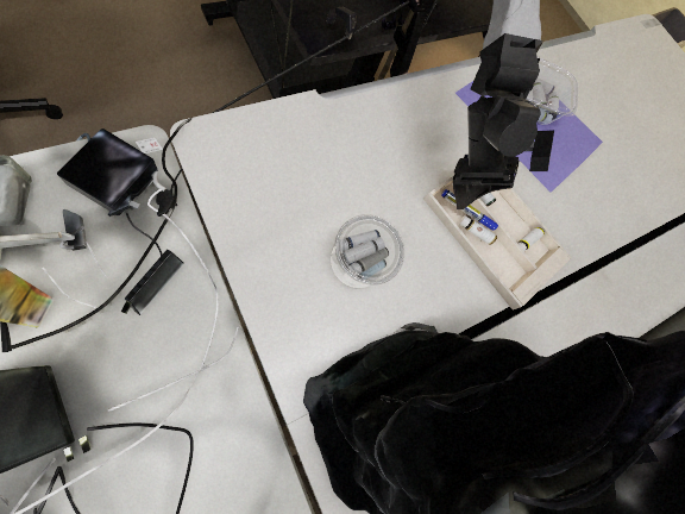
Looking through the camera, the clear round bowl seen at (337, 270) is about 63 cm away.
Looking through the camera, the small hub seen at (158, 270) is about 53 cm away.
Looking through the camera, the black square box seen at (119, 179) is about 56 cm away.
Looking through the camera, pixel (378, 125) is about 79 cm away.
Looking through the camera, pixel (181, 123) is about 66 cm away.
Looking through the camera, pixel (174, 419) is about 51 cm away.
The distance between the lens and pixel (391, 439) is 29 cm.
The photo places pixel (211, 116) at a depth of 69 cm.
